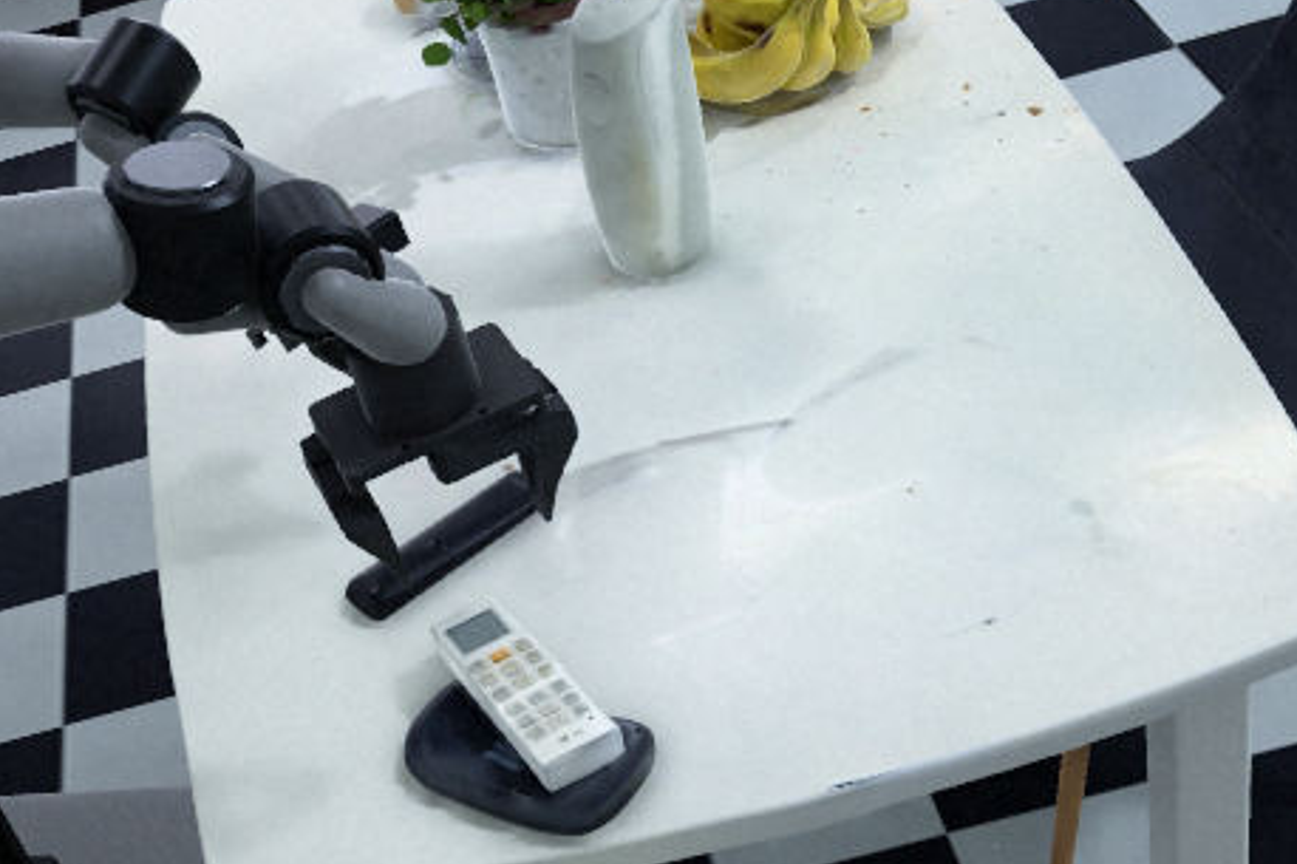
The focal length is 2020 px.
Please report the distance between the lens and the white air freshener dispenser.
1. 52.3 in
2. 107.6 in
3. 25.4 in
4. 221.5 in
1
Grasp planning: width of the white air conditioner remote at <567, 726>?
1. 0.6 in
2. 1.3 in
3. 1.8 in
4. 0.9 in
3
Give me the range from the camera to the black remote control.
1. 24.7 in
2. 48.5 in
2
